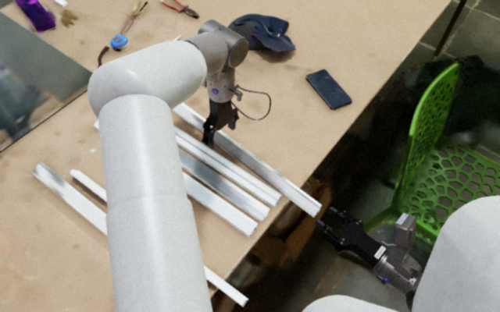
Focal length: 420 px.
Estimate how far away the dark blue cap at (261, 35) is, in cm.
122.4
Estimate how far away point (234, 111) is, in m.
0.963
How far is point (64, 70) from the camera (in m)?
1.194
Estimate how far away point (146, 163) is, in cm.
43.2
